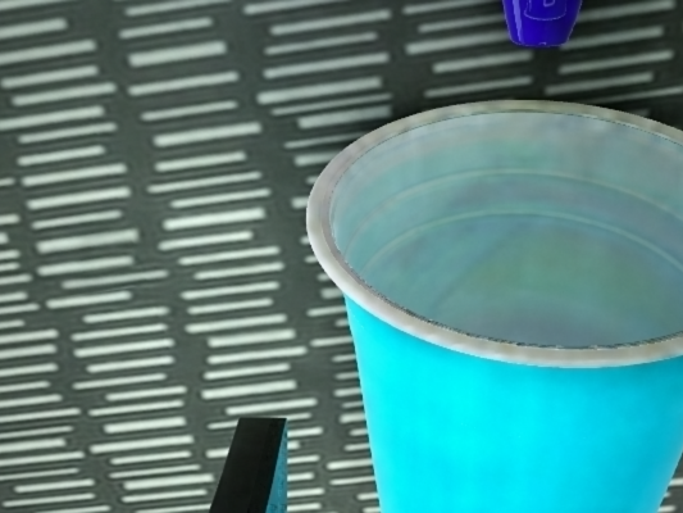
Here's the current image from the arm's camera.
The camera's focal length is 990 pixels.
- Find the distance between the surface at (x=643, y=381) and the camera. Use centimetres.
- That's 17.8 cm.
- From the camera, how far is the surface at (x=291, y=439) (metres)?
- The camera is 0.293 m from the surface at (x=291, y=439).
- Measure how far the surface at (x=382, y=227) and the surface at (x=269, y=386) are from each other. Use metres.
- About 0.073 m apart.
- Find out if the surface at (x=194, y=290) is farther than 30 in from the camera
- No
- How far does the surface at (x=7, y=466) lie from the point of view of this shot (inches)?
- The surface at (x=7, y=466) sits about 11.9 in away.
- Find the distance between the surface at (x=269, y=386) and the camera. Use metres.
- Its depth is about 0.285 m.
